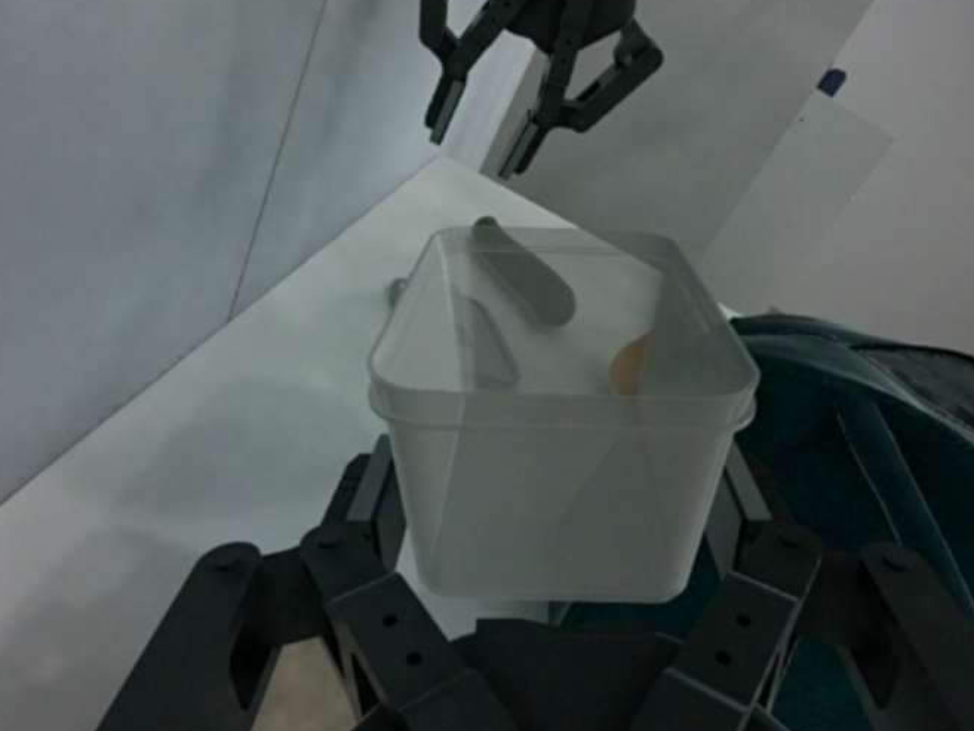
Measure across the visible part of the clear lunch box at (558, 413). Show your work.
Real size: about 7.8 cm
Opposite edges: (372, 409), (753, 418)
Apparent size = sqrt((753 - 372)^2 + (418 - 409)^2) = 381 px
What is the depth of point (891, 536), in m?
0.27
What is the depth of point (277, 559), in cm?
13.3
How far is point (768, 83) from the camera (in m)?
1.80
